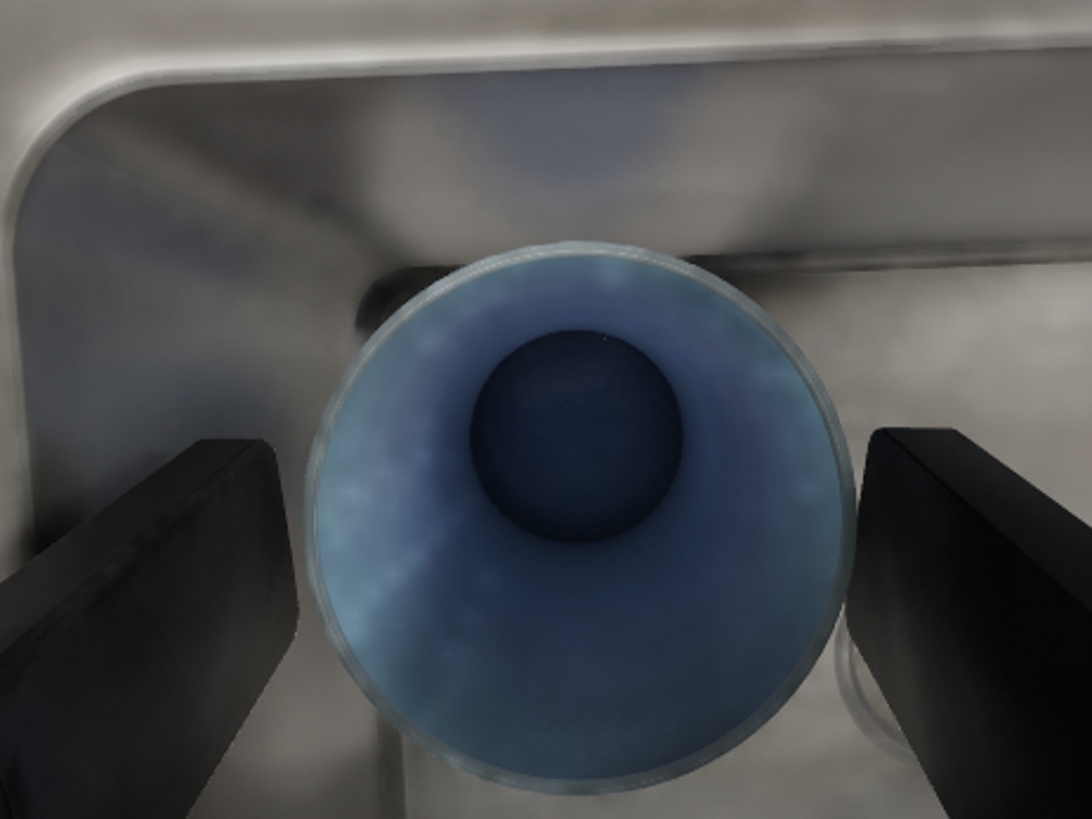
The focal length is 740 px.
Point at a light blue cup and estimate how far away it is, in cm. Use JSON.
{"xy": [548, 621], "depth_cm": 9.6}
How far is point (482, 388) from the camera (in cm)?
12.6
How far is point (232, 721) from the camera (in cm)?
6.2
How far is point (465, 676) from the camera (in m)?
0.077
